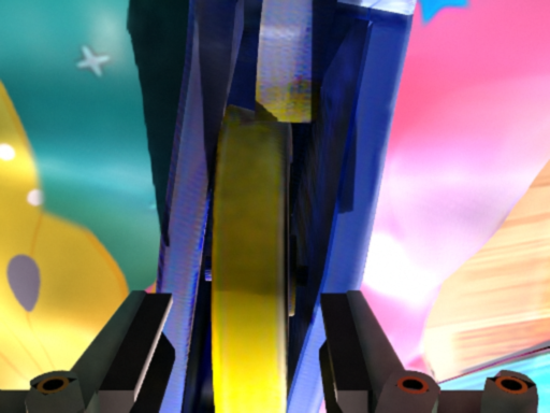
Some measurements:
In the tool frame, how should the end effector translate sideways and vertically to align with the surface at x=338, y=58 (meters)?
The sideways and vertical offset from the gripper's axis to the surface at x=338, y=58 is 0.029 m to the right and 0.075 m up.
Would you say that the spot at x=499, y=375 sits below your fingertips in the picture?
Yes.
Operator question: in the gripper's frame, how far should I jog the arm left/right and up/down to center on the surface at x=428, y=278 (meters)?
In the end effector's frame, pointing the fingers straight at the surface at x=428, y=278 calls for a shift of 0.082 m to the right and 0.031 m down.
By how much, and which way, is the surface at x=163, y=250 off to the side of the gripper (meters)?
Should be 0.025 m to the left.
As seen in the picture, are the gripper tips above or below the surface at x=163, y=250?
The gripper tips appear below the surface at x=163, y=250 in the picture.
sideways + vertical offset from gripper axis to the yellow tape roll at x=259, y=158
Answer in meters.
You'd move 0.004 m to the right and 0.048 m up.
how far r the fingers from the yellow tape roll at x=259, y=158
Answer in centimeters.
Distance is 4.9 cm.
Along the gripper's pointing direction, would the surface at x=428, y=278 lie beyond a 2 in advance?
yes
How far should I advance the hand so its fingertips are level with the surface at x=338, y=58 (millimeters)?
Looks like 42 mm.
